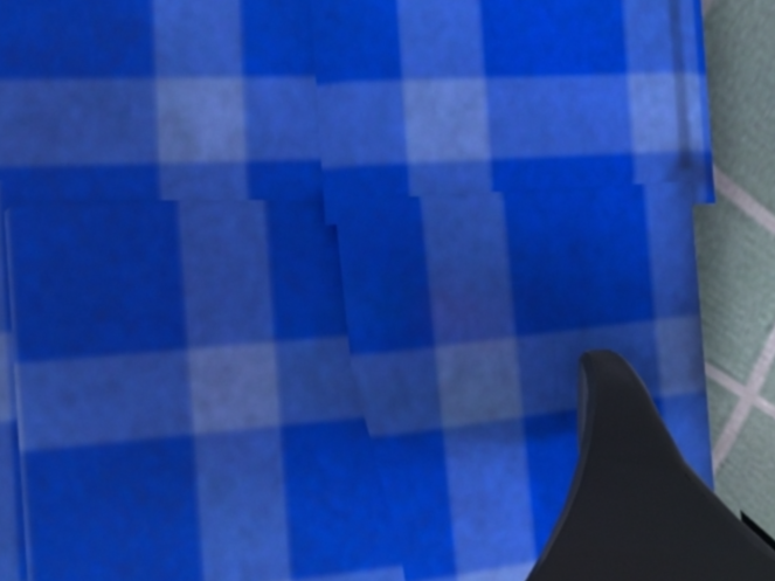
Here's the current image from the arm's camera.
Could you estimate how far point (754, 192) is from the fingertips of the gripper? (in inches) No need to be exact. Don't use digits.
two inches
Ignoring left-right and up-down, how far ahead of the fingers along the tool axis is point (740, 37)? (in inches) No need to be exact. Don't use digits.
two inches
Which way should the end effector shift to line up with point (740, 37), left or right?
right
